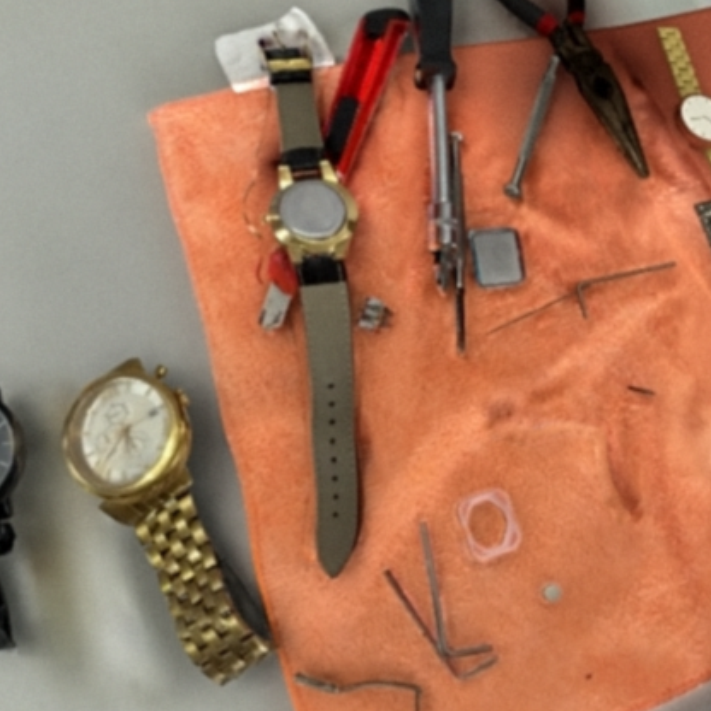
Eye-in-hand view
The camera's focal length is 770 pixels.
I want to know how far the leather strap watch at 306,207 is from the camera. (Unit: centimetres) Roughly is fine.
Close to 27 cm.
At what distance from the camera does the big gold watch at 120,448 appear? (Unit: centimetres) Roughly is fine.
The big gold watch at 120,448 sits about 25 cm away.
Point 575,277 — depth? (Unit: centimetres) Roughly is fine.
29 cm or so.
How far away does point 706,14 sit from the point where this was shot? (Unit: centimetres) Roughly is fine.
33 cm.
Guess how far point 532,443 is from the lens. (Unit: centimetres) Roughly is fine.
It's roughly 28 cm from the lens.
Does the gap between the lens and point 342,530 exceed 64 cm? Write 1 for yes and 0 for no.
0
